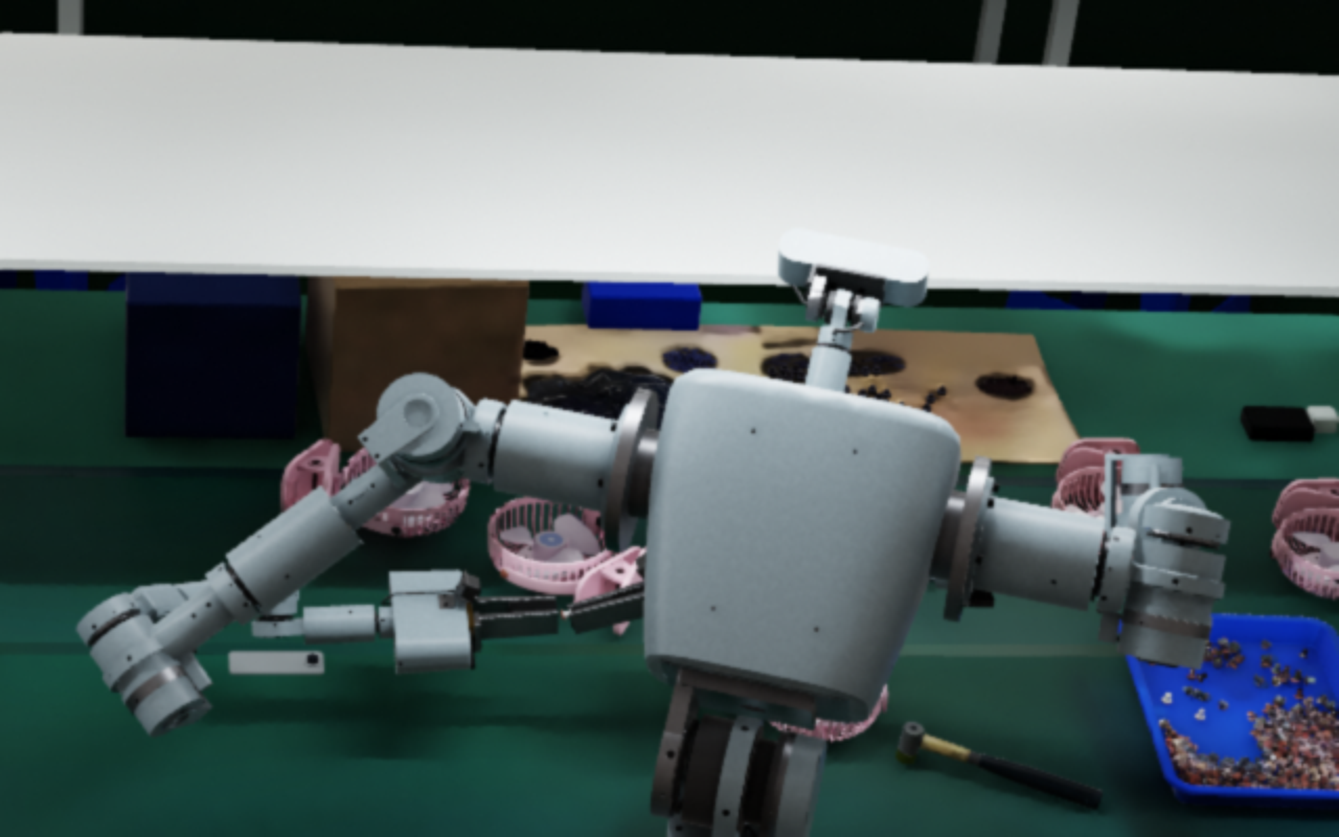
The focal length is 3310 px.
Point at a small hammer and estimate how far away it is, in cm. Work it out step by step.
Location: (909, 750)
Opposite edges: (899, 740), (1100, 789)
Span in pixels = √((1100 − 899)² + (789 − 740)²) = 207 px
Real span ≈ 23.5 cm
Depth = focal length × real span / span in pixels = 3310 × 23.5 / 207 = 375.8 cm
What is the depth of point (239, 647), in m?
3.910
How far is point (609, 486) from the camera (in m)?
3.256
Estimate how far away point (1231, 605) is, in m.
4.195
